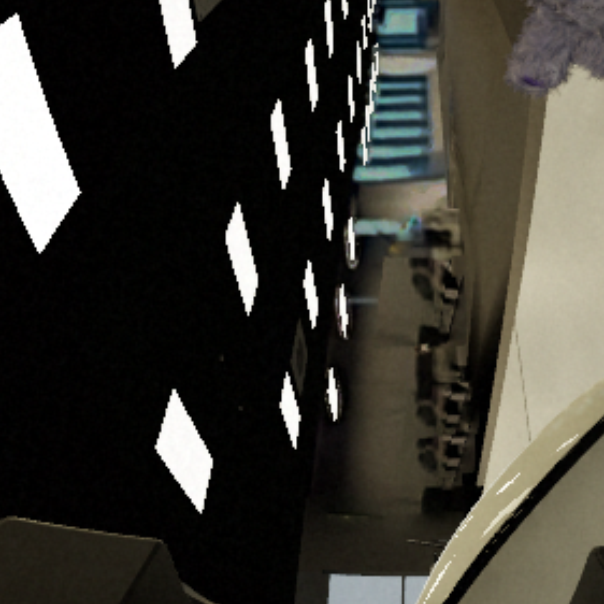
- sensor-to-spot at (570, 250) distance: 55 cm
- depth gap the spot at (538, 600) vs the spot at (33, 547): 11 cm
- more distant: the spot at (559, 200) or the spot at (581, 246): The spot at (559, 200)
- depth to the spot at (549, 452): 10 cm
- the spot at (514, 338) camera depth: 91 cm
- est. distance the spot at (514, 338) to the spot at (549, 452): 86 cm
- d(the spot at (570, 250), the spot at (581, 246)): 4 cm
